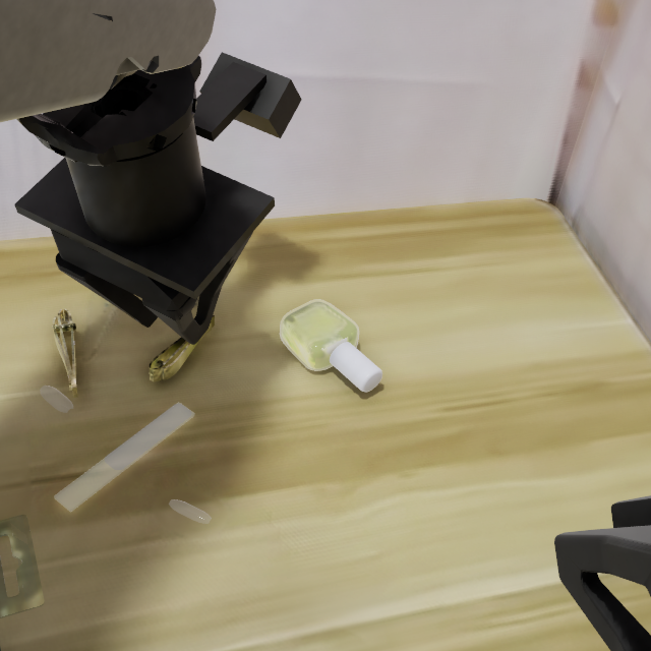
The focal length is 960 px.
To fit around the yellow-green nail polish bottle @ (326, 322), the fingers should spread 38 millimetres.
The yellow-green nail polish bottle @ (326, 322) and the translucent nail file @ (99, 473) are 151 millimetres apart.
